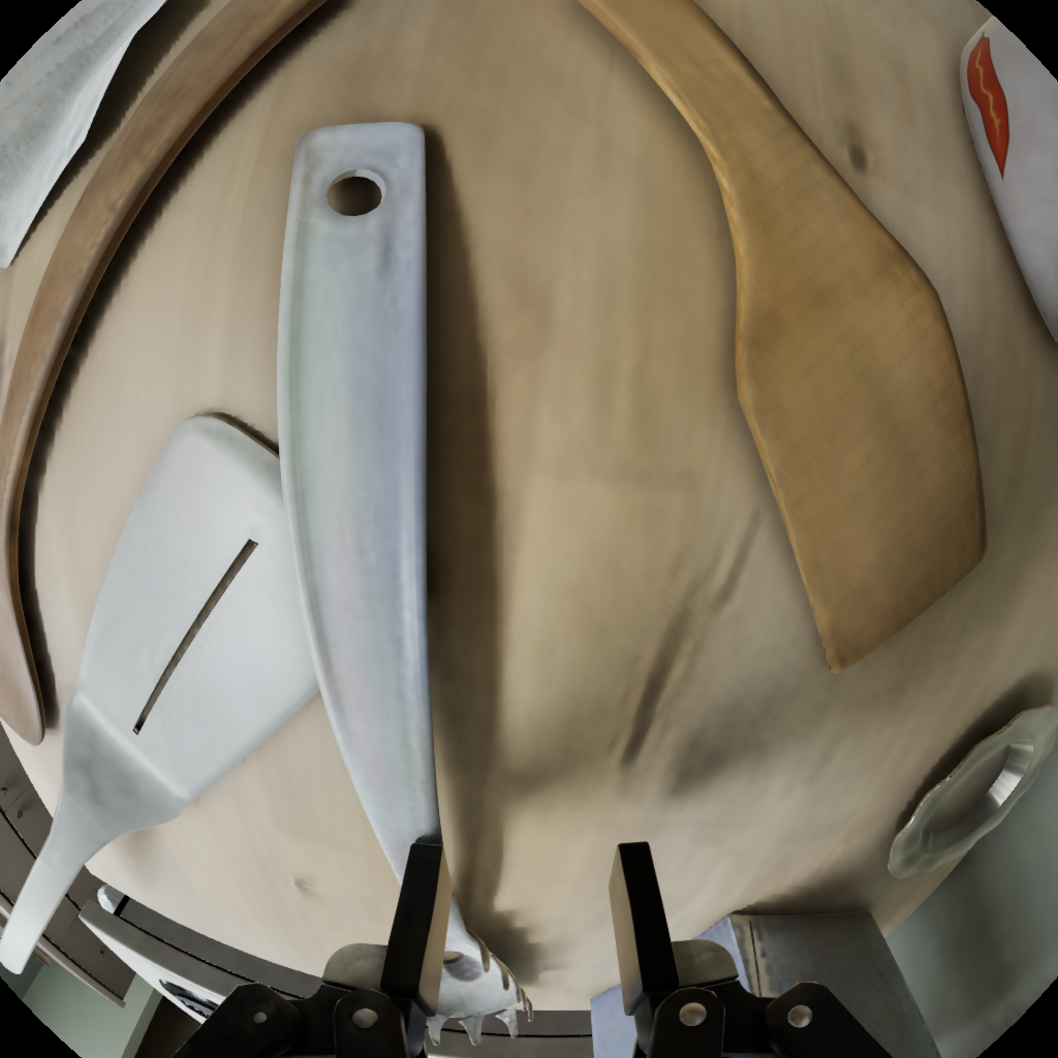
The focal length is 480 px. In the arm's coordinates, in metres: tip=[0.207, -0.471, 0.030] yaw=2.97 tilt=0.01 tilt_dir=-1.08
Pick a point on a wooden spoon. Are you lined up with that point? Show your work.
Wooden spoon: pixel (29, 384)
Going straight down, the gripper lands at: (530, 803)
Error right in the picture ≈ -0.128 m
Error up in the picture ≈ 0.118 m
Picture right, in the arm's axes = (cos(yaw), sin(yaw)) = (cos(2.97), sin(2.97)) = (-0.985, 0.171)
Picture up, in the arm's axes = (-sin(yaw), cos(yaw)) = (-0.171, -0.985)
Move = error right × picture right + error up × picture up = -0.128 × (-0.985, 0.171) + 0.118 × (-0.171, -0.985) = (0.106, -0.138) m
Target = tip + move = (0.207, -0.471) + (0.106, -0.138) = (0.313, -0.609) m
Distance to move = √(0.106² + (-0.138)²) = 0.174 m
Lined up (within 0.02 m)? 0.174 ≥ 0.02, so no
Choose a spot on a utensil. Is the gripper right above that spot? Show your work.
Utensil: pixel (378, 409)
Going straight down, the gripper lands at: (530, 803)
Error right in the picture ≈ -0.023 m
Error up in the picture ≈ 0.099 m
Picture right, in the arm's axes = (cos(yaw), sin(yaw)) = (cos(2.97), sin(2.97)) = (-0.985, 0.171)
Picture up, in the arm's axes = (-sin(yaw), cos(yaw)) = (-0.171, -0.985)
Move = error right × picture right + error up × picture up = -0.023 × (-0.985, 0.171) + 0.099 × (-0.171, -0.985) = (0.006, -0.101) m
Target = tip + move = (0.207, -0.471) + (0.006, -0.101) = (0.213, -0.572) m
Distance to move = √(0.006² + (-0.101)²) = 0.101 m
Lined up (within 0.02 m)? 0.101 ≥ 0.02, so no
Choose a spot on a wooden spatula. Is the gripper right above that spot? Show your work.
Wooden spatula: pixel (823, 292)
Going straight down, the gripper lands at: (530, 803)
Error right in the picture ≈ 0.055 m
Error up in the picture ≈ 0.123 m
Picture right, in the arm's axes = (cos(yaw), sin(yaw)) = (cos(2.97), sin(2.97)) = (-0.985, 0.171)
Picture up, in the arm's axes = (-sin(yaw), cos(yaw)) = (-0.171, -0.985)
Move = error right × picture right + error up × picture up = 0.055 × (-0.985, 0.171) + 0.123 × (-0.171, -0.985) = (-0.075, -0.112) m
Target = tip + move = (0.207, -0.471) + (-0.075, -0.112) = (0.132, -0.583) m
Distance to move = √((-0.075)² + (-0.112)²) = 0.135 m
Lined up (within 0.02 m)? 0.135 ≥ 0.02, so no
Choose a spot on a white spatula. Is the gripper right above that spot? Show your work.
White spatula: pixel (237, 662)
Going straight down, the gripper lands at: (530, 803)
Error right in the picture ≈ -0.070 m
Error up in the picture ≈ 0.044 m
Picture right, in the arm's axes = (cos(yaw), sin(yaw)) = (cos(2.97), sin(2.97)) = (-0.985, 0.171)
Picture up, in the arm's axes = (-sin(yaw), cos(yaw)) = (-0.171, -0.985)
Move = error right × picture right + error up × picture up = -0.070 × (-0.985, 0.171) + 0.044 × (-0.171, -0.985) = (0.061, -0.055) m
Target = tip + move = (0.207, -0.471) + (0.061, -0.055) = (0.268, -0.526) m
Distance to move = √(0.061² + (-0.055)²) = 0.082 m
Lined up (within 0.02 m)? 0.082 ≥ 0.02, so no
